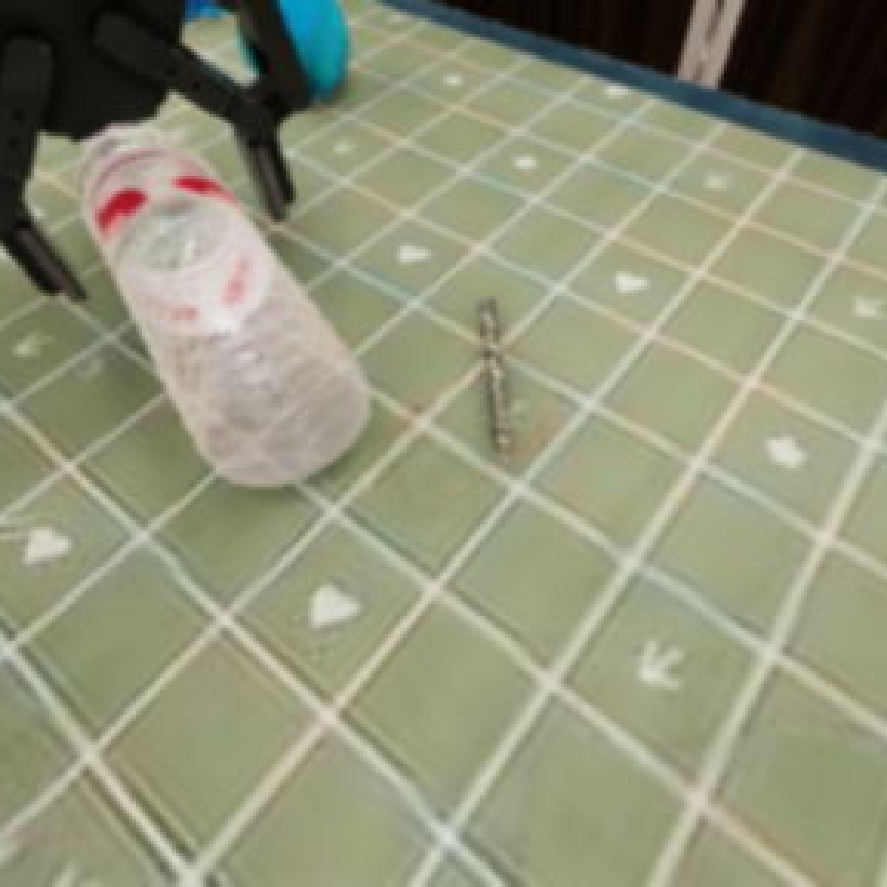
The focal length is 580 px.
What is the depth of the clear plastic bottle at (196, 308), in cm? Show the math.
True size ~ 5.4 cm
Edge pixels: (145, 339), (279, 259)
Apparent size = sqrt((279 - 145)**2 + (339 - 259)**2) = 156 px
Depth = focal length * true size / apparent size = 580 * 5.4 / 156 = 20.1 cm
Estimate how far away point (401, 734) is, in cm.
17.2
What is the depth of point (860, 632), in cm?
18.5
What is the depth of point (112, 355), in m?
0.256
